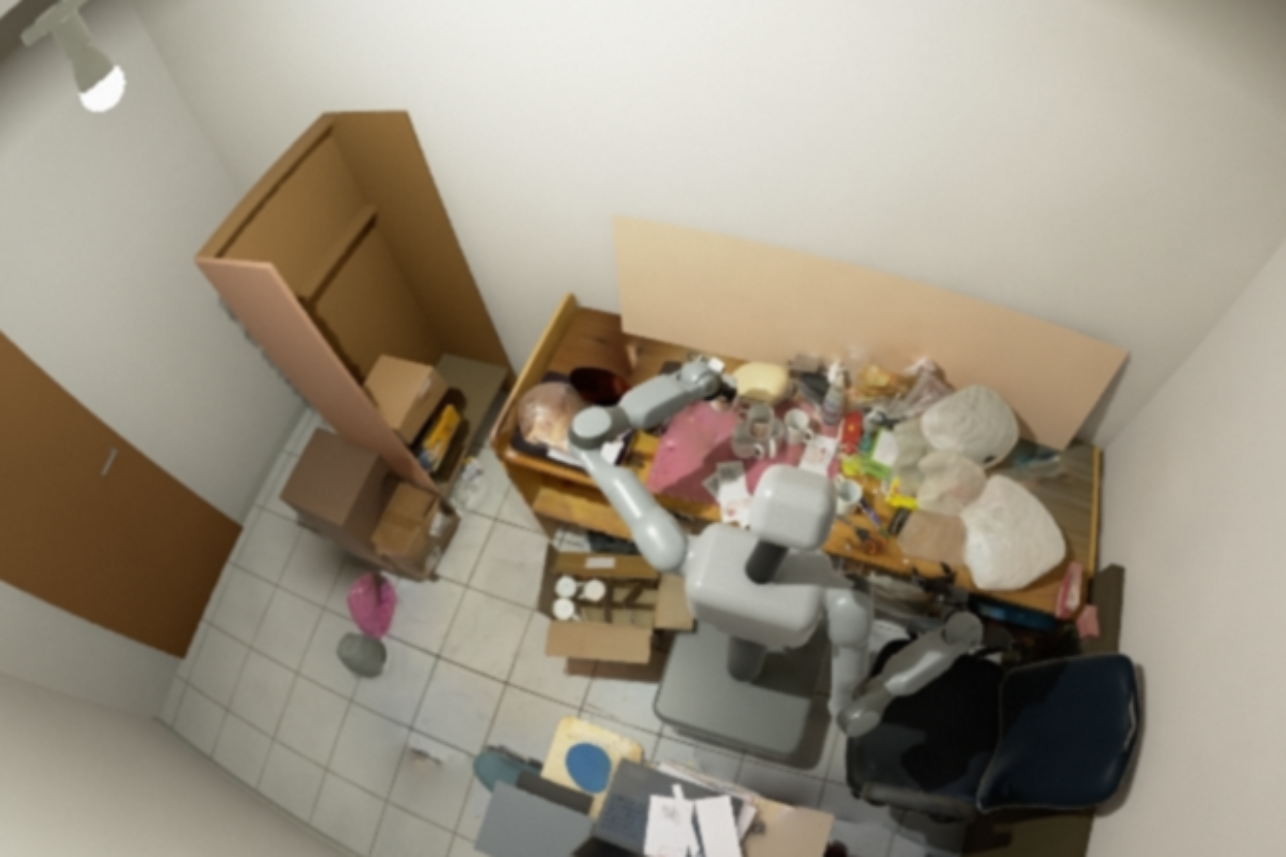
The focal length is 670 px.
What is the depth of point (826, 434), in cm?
225.0
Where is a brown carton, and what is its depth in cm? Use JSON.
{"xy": [354, 496], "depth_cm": 241.2}
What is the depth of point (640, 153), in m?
1.746
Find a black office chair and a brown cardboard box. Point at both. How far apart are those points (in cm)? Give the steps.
Black office chair: pixel (1045, 750), depth ≈ 172.4 cm
Brown cardboard box: pixel (624, 639), depth ≈ 241.6 cm
Difference in the image plane ≈ 134.5 cm
Depth difference = 241.6 - 172.4 = 69.2 cm
Distance = sqrt(difference in the image plane^2 + depth difference^2) = sqrt(134.5^2 + 69.2^2) = 151.3 cm
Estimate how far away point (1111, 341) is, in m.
1.810
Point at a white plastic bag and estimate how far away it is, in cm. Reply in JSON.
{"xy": [1006, 544], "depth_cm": 195.9}
